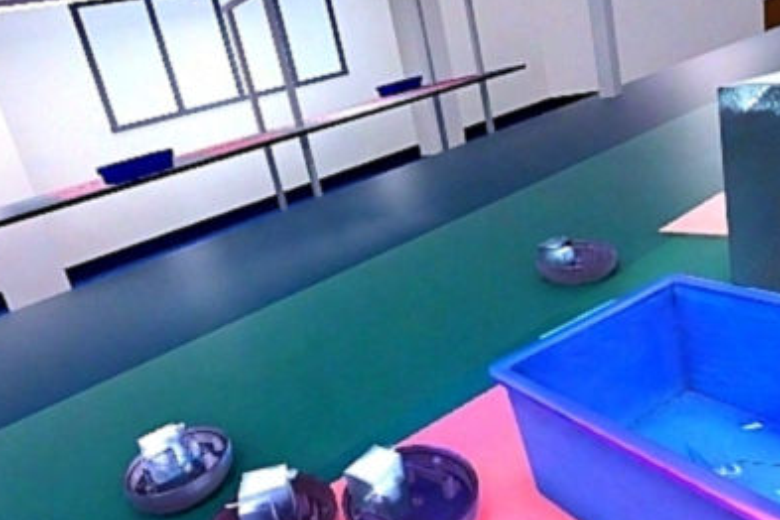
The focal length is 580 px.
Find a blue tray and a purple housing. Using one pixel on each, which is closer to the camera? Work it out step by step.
Blue tray: at (626, 390), depth ≈ 28.8 cm
Purple housing: at (552, 260), depth ≈ 50.0 cm
Comparison: 28.8 < 50.0
Closer: blue tray
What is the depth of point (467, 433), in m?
0.322
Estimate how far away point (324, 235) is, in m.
0.849
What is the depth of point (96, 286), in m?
0.897
